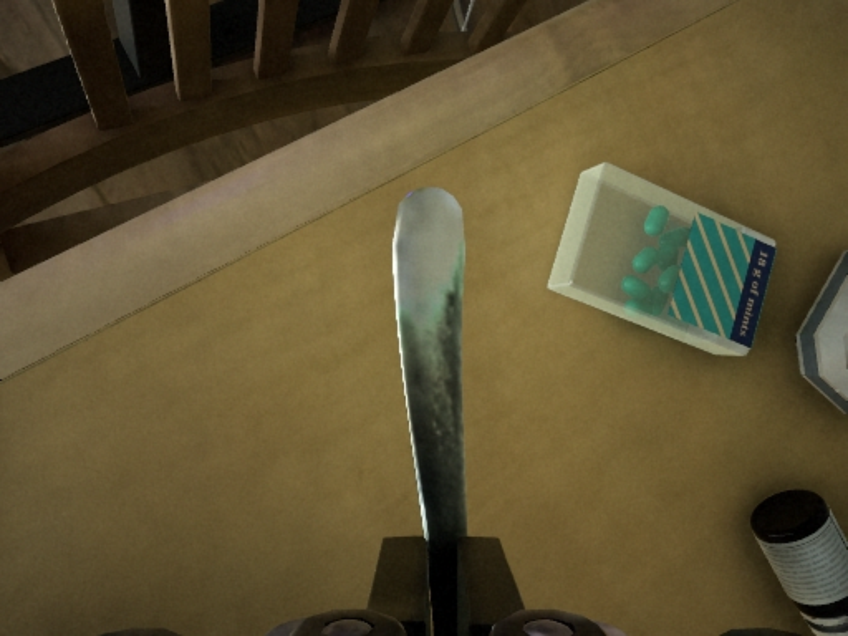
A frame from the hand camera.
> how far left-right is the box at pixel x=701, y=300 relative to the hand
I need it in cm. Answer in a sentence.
The sideways correction needed to align the end effector with the box at pixel x=701, y=300 is 8.9 cm to the right.
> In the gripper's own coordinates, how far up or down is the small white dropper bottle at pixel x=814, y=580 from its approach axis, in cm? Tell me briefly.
Move the gripper 4.1 cm down.
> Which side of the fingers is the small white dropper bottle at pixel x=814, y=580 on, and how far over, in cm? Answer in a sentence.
The sideways correction needed to align the end effector with the small white dropper bottle at pixel x=814, y=580 is 12.9 cm to the right.
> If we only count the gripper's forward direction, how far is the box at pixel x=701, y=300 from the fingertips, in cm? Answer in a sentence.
Depth-wise, along the approach, the box at pixel x=701, y=300 lies in front of the fingers by 12.8 cm.
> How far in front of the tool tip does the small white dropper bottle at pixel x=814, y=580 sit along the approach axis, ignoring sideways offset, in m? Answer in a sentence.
Only counting the approach direction, the small white dropper bottle at pixel x=814, y=580 is forward of the fingertip plane by 0.134 m.
